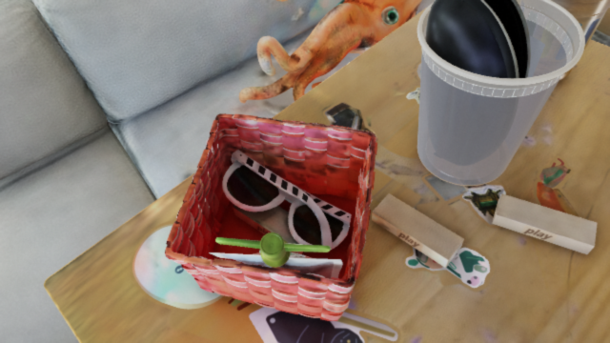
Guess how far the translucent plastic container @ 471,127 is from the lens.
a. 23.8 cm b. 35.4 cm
b

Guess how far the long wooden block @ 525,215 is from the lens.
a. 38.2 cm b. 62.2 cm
a

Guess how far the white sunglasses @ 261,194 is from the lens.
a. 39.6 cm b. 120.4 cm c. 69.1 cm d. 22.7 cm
a

